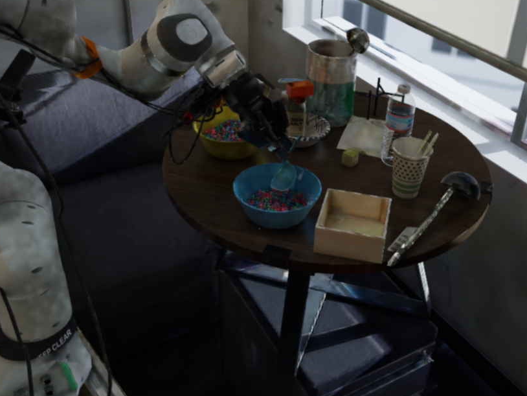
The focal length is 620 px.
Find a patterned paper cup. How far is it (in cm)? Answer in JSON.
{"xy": [406, 175], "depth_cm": 131.3}
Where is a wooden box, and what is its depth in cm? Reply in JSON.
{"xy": [358, 224], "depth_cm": 125.0}
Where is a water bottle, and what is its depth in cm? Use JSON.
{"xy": [397, 126], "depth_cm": 139.5}
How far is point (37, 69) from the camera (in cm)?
252.4
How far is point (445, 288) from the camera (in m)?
2.274
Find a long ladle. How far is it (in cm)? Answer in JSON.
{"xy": [457, 178], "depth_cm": 131.2}
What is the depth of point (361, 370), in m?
1.500
